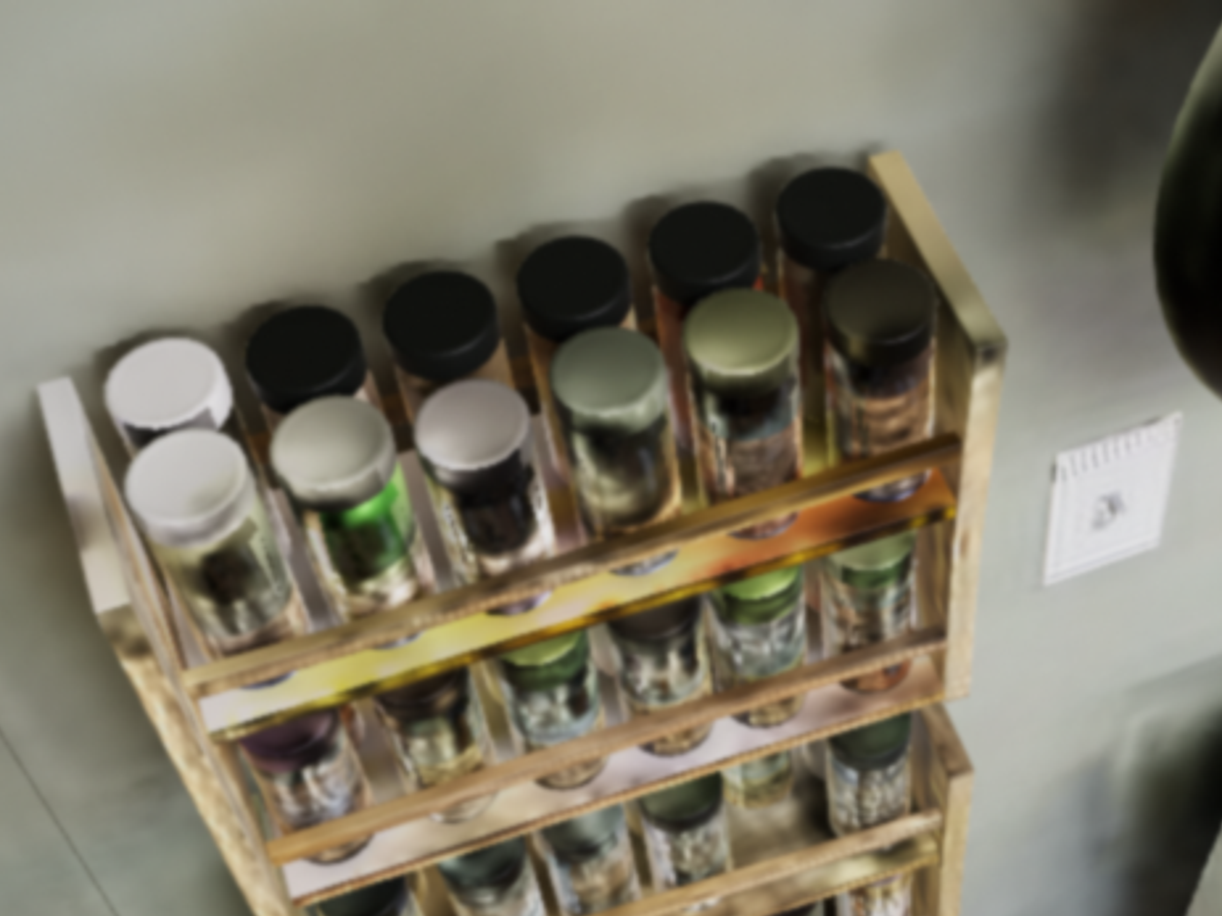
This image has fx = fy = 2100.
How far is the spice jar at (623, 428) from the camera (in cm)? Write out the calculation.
Physical size ≈ 3.9 cm
Endpoints: (562, 442), (670, 419)
Apparent size = √((670 - 562)² + (442 - 419)²) = 110 px
Distance from the camera = focal length × physical size / apparent size = 2100 × 3.9 / 110 = 74.5 cm
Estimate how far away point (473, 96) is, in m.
0.71
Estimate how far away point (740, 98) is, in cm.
75.9
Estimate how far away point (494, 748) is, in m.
0.91
